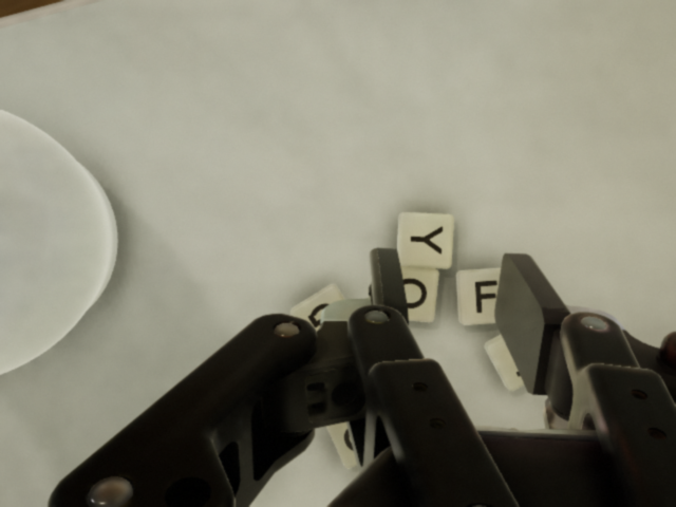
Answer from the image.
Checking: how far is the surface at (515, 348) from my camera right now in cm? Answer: 15.3 centimetres.
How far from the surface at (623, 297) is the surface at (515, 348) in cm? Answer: 9.0 centimetres.
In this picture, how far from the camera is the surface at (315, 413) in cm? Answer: 12.1 centimetres.
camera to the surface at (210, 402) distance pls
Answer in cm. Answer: 9.6 centimetres.
